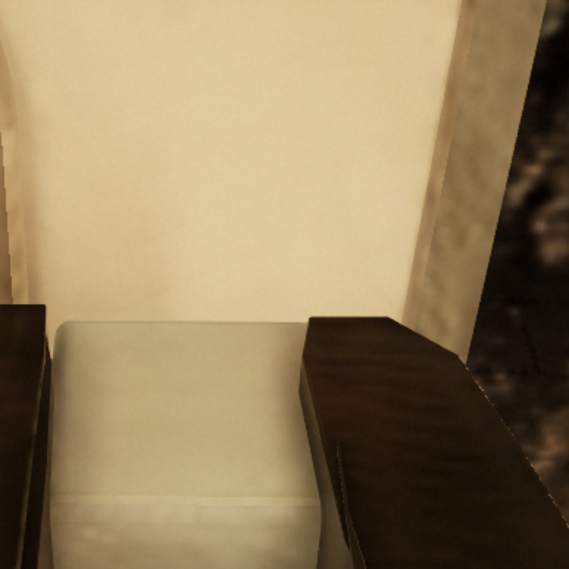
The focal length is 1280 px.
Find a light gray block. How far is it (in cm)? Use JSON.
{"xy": [137, 496], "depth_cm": 9.7}
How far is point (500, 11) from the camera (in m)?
0.135
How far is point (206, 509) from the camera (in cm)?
9.6
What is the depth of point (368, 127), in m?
0.150
